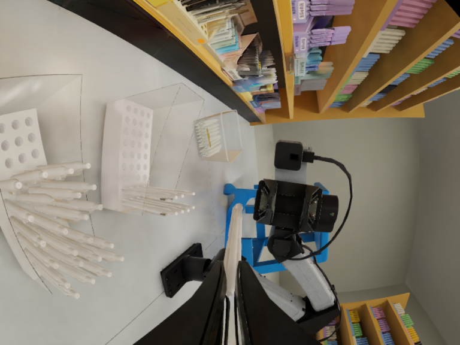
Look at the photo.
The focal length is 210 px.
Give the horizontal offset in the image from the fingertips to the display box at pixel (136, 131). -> Roughly 12.9 centimeters to the left for the display box at pixel (136, 131).
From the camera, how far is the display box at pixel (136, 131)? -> It's 26.8 centimeters away.
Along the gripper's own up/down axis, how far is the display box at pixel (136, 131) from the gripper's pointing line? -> The display box at pixel (136, 131) is 4.0 centimeters up.
